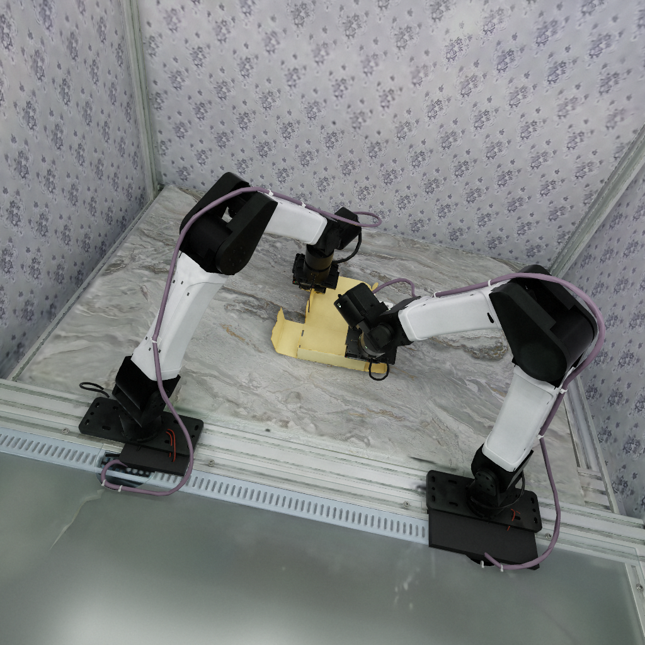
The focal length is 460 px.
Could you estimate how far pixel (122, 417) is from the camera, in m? 0.744
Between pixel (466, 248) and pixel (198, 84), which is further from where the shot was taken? pixel (466, 248)
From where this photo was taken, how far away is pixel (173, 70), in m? 1.135
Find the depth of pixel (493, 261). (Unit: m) 1.334
